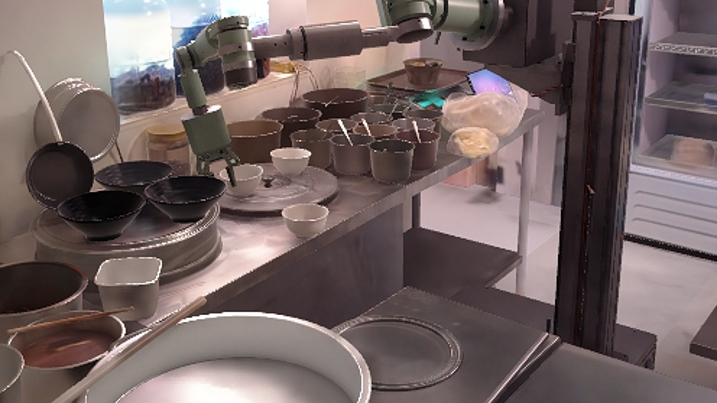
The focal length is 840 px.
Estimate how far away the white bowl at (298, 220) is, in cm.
199.5
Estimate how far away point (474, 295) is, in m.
2.600
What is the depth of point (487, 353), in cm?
133.9
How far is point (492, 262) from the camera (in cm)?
321.2
